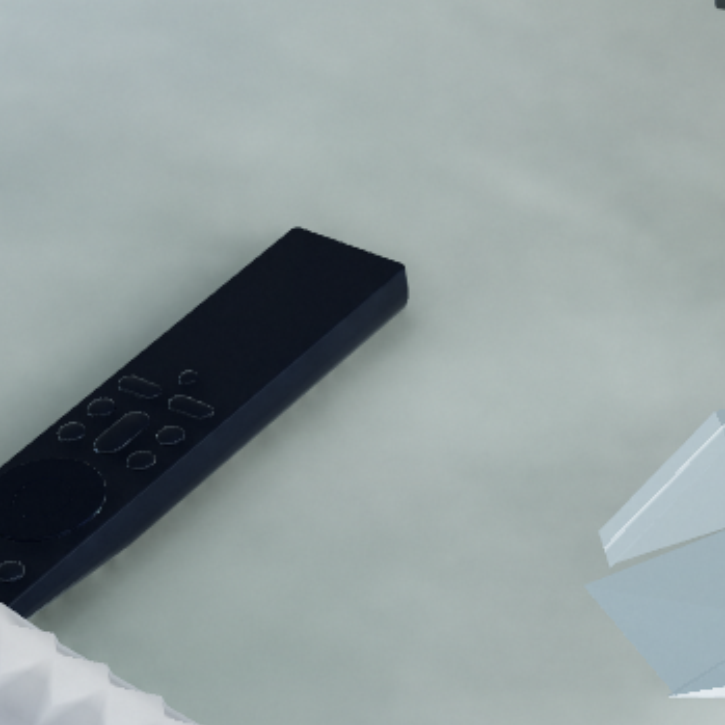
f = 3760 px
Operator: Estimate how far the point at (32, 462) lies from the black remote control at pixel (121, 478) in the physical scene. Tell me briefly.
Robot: It's about 2.4 centimetres.
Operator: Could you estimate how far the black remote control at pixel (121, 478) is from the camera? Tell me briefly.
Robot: 91.0 centimetres.
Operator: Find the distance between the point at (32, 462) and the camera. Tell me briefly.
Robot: Its depth is about 91.9 centimetres.
